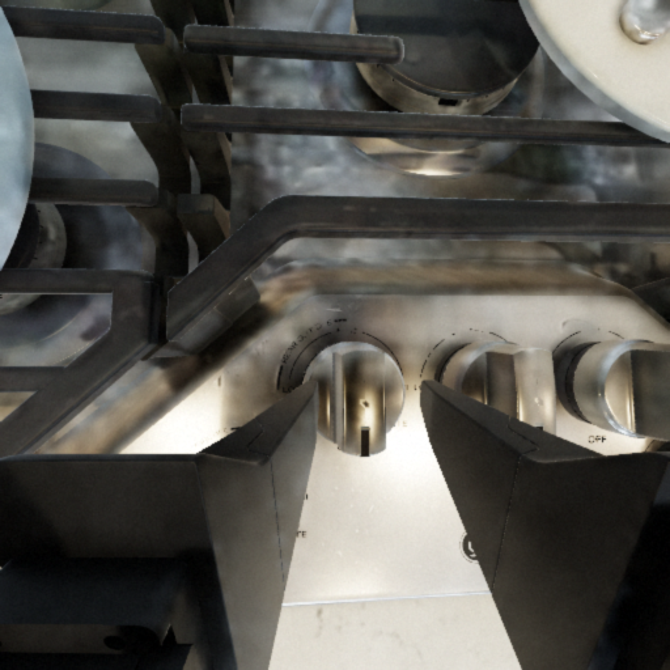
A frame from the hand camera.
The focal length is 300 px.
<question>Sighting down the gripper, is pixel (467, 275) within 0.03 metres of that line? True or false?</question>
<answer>False.</answer>
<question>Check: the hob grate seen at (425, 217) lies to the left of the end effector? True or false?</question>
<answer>False.</answer>
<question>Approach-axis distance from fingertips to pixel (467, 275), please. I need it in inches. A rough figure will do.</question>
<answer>Roughly 3 inches.</answer>
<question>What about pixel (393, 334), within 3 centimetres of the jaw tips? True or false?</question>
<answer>False.</answer>
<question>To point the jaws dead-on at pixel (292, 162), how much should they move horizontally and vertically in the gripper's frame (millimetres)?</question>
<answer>41 millimetres to the left, 98 millimetres up.</answer>
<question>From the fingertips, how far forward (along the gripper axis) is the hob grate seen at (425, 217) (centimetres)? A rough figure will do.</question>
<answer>Roughly 3 centimetres.</answer>
